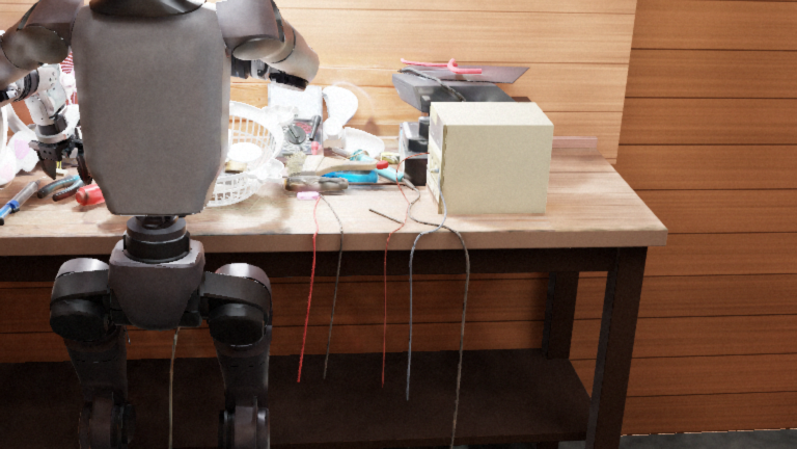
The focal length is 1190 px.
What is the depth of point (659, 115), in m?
2.410
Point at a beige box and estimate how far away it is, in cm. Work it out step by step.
Location: (496, 153)
Edges: (427, 157), (551, 157)
Span in pixels = 551 - 427 = 124 px
Actual span ≈ 21.9 cm
Depth = focal length × actual span / span in pixels = 1190 × 21.9 / 124 = 210.2 cm
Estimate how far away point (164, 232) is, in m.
1.686
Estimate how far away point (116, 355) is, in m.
1.876
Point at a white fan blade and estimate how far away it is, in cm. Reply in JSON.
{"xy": [339, 110], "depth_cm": 228.4}
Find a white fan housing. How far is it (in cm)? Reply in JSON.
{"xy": [230, 172], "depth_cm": 202.8}
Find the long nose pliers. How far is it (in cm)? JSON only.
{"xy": [60, 183], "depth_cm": 204.7}
